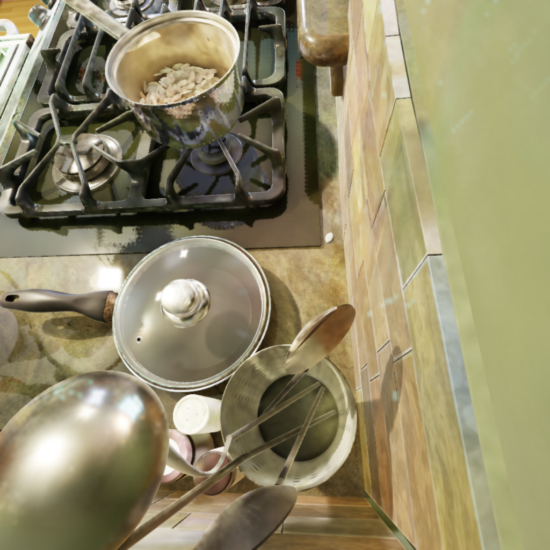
Question: Please identify which of the big spoon at (261,519) and the glass pot lid at (185,339) is nearest the camera.
Answer: big spoon

Question: Can you tell how far the stovetop grate at (83,29) is from the camera (mm)? Leave out the unit.
Answer: 700

Question: How far are the glass pot lid at (185,339) and the big spoon at (261,519) from each other (mm)? Leave out the unit.
Answer: 268

